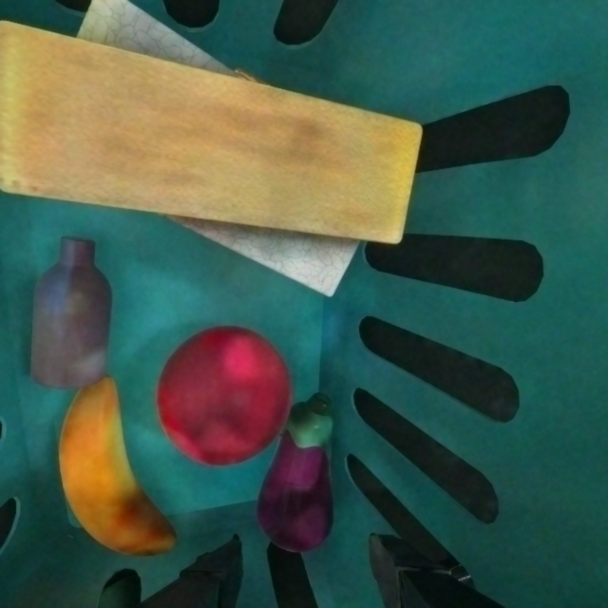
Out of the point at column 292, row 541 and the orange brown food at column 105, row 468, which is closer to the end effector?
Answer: point at column 292, row 541
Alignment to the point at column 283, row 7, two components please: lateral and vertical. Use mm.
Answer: left: 8; up: 173
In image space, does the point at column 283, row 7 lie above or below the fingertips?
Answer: above
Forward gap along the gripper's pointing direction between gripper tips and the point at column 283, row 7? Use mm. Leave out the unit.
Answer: 37
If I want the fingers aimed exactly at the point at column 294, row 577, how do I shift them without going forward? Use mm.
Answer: left: 5; down: 68
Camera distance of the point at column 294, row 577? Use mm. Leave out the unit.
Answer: 200
